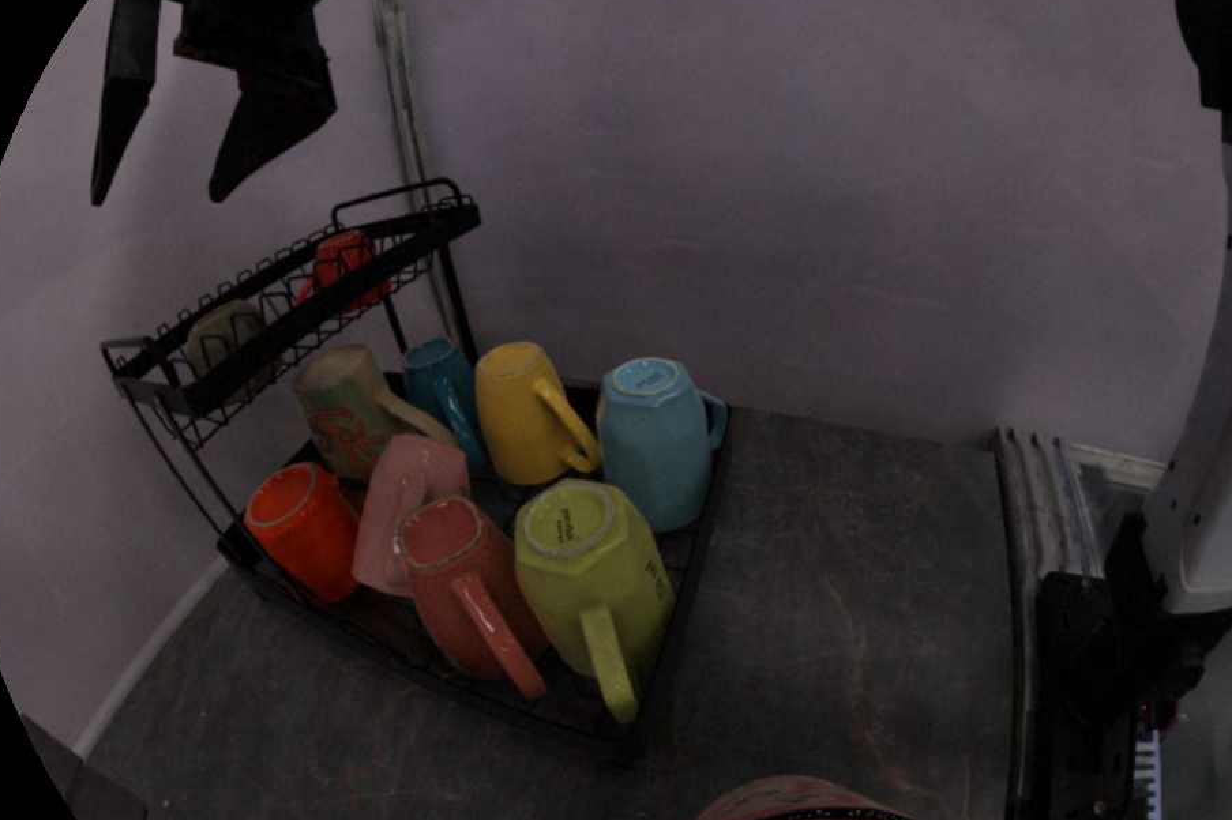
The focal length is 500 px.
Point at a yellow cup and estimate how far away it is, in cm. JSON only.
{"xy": [530, 421], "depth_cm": 37.9}
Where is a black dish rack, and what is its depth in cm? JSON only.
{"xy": [312, 316], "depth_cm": 21.3}
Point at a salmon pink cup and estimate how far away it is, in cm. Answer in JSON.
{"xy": [450, 564], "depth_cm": 22.6}
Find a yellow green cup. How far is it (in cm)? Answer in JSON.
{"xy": [597, 625], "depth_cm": 22.1}
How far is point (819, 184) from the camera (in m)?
0.41
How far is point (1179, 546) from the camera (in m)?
0.13
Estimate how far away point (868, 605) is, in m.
0.33
